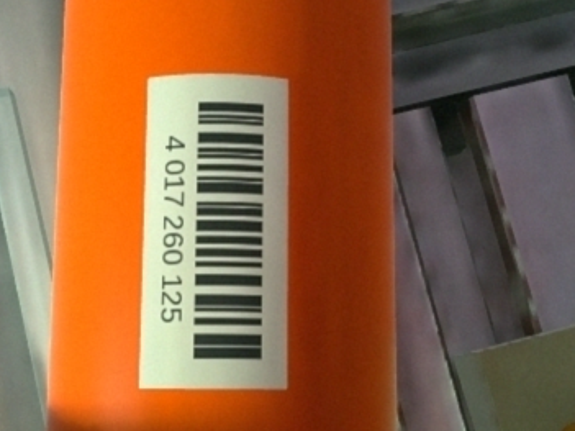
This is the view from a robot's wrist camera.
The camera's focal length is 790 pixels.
The camera is separated from the orange bottle @ <176, 294> by 0.090 metres.
The camera is separated from the spot at <280, 74> by 0.097 metres.
The camera is separated from the spot at <492, 104> by 0.168 metres.
